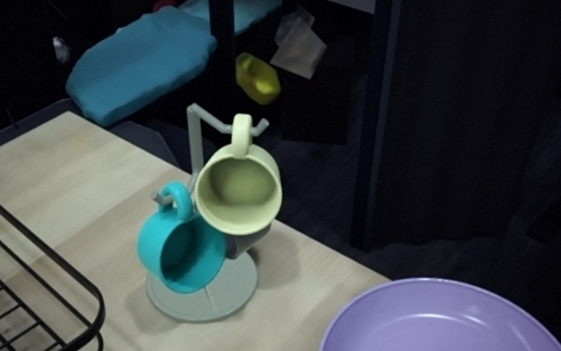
What's the camera depth reading for the spot at (490,225)? Roughly is fine.

6 ft.

What's the depth to the teal cup located at (183,240)? Roughly is fine.

2 ft.

So which is further, the pale yellow-green mug located at (235,173) or the spot at (310,70)?

The spot at (310,70).

What's the distance to the spot at (122,88) from the camera position? Roughly is fine.

4 ft.

